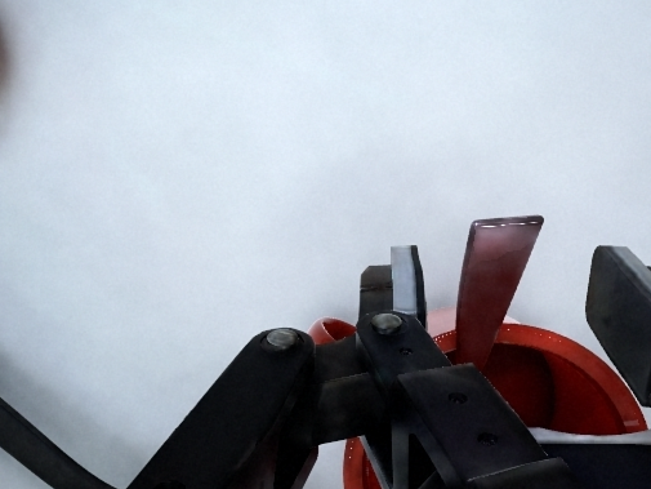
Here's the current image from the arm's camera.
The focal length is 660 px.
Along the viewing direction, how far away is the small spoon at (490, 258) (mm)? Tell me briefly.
Maybe 148 millimeters.
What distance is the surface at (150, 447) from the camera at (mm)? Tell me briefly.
Depth: 289 millimeters.
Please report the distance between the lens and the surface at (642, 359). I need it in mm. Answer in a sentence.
The depth is 133 millimeters.
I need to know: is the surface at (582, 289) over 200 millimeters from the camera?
Yes
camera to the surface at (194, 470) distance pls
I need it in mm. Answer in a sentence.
The surface at (194, 470) sits about 87 millimeters away.
